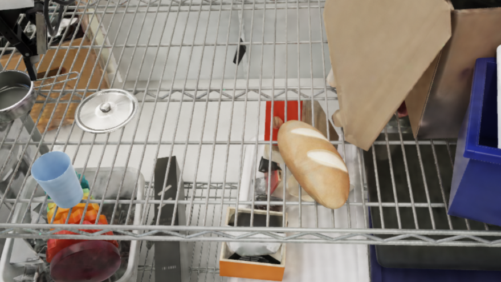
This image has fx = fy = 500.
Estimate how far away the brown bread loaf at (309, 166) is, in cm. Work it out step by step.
Physical span ≈ 6.2 cm
Edge pixels: (295, 178), (335, 147)
Span in pixels = √((335 − 295)² + (178 − 147)²) = 51 px
Distance = focal length × physical span ÷ span in pixels = 500 × 6.2 ÷ 51 = 60.8 cm
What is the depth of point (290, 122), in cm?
66.3
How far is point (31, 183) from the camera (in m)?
1.28
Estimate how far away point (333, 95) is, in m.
1.80
